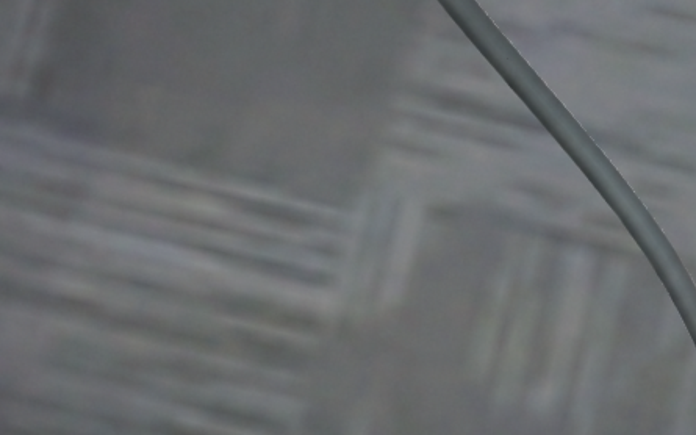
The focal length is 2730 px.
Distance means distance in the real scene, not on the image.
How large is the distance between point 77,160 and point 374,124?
12.0cm

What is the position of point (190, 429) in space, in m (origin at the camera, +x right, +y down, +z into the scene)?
(-0.061, 0.082, 1.061)

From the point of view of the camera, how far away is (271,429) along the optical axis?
1059mm

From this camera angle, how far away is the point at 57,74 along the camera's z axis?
1.105m

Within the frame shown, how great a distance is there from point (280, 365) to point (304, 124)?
3.90 inches

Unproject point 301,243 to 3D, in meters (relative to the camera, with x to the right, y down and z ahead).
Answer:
(-0.019, 0.010, 1.079)

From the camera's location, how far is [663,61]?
109.1 centimetres

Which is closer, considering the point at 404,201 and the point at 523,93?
the point at 523,93

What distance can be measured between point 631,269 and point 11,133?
25.4 cm

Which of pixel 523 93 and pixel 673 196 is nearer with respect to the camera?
pixel 523 93

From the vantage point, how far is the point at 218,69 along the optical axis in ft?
3.613

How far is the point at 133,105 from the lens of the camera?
43.27 inches

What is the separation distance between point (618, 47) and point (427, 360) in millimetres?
149

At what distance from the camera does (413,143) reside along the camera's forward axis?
1.088 m

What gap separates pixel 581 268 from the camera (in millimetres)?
1069

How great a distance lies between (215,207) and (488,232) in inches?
4.30

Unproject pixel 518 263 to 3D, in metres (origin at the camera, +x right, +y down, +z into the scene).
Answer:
(0.067, 0.018, 1.071)

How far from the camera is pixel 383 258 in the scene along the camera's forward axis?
1.075 m

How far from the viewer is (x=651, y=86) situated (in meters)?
1.088

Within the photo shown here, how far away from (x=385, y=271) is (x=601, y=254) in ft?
0.279
